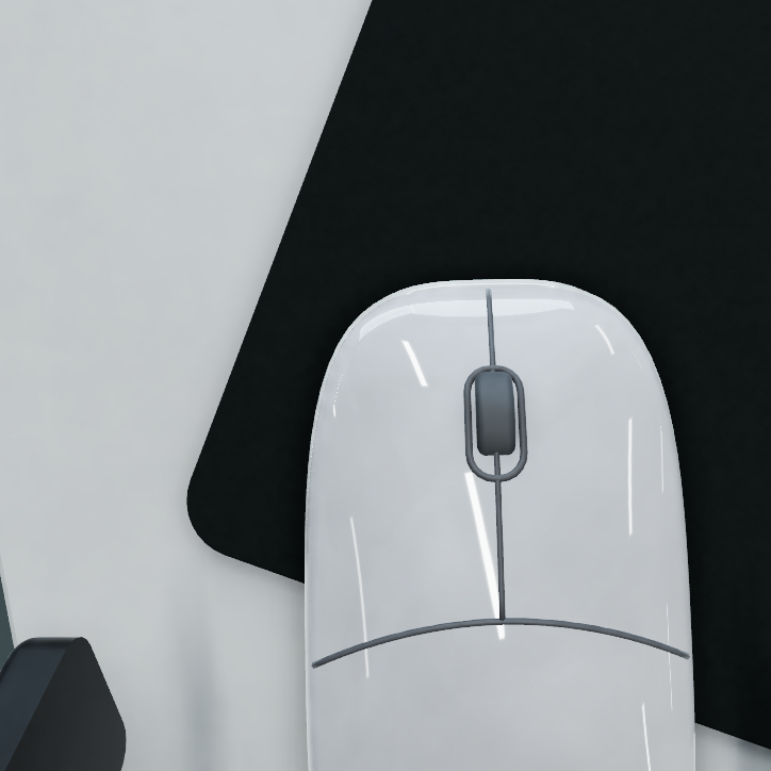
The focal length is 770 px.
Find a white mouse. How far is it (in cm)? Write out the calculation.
Position in the image: (497, 768)
Endpoints: (305, 643), (690, 637)
Size in pixels = sqrt((690 - 305)^2 + (643 - 637)^2) = 385 px
True size ≈ 5.6 cm
Depth = focal length * true size / size in pixels = 770 * 5.6 / 385 = 11.2 cm
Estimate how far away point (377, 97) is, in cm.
13.5
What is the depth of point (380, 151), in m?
0.134
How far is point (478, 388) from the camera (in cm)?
11.1
